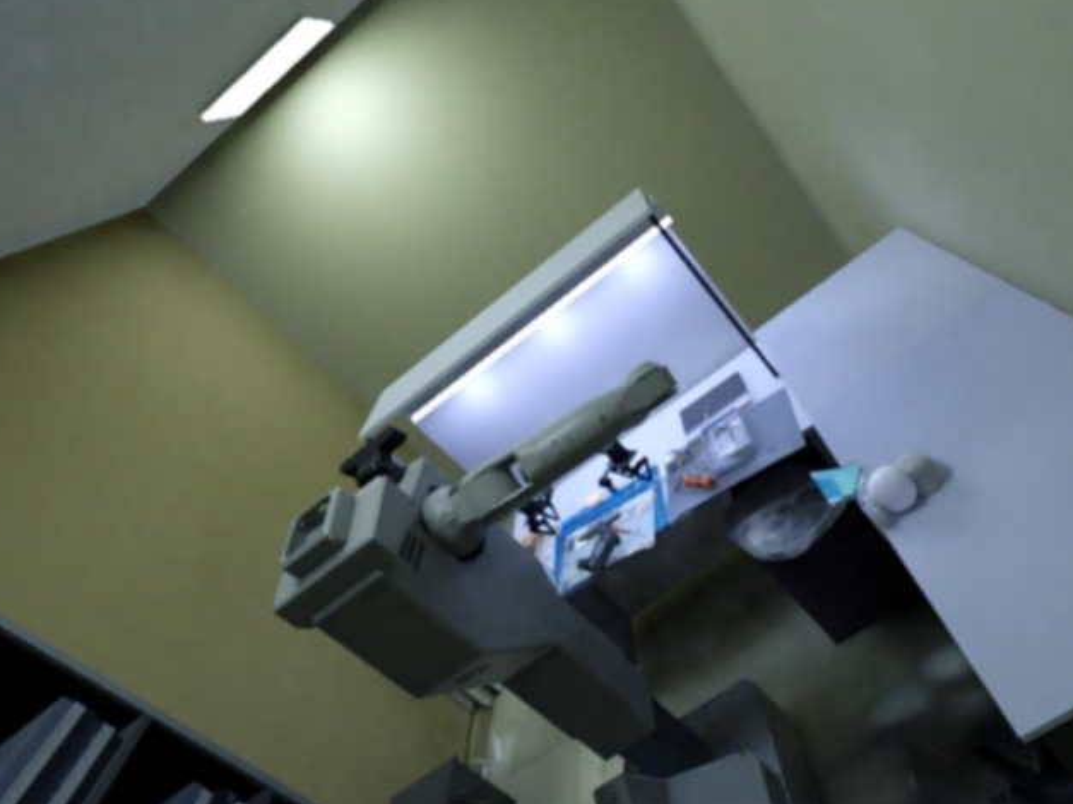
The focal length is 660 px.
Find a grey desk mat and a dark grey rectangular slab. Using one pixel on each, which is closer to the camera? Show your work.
Grey desk mat: at (765, 419), depth: about 204.1 cm
Dark grey rectangular slab: at (719, 401), depth: about 226.1 cm
Comparison: 204.1 < 226.1
Answer: grey desk mat
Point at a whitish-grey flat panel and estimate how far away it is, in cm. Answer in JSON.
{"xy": [634, 508], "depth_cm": 212.5}
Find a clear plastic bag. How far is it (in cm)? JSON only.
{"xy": [772, 529], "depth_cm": 198.3}
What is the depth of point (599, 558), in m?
1.968
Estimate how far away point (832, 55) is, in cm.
179.9
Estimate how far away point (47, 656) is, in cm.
142.0
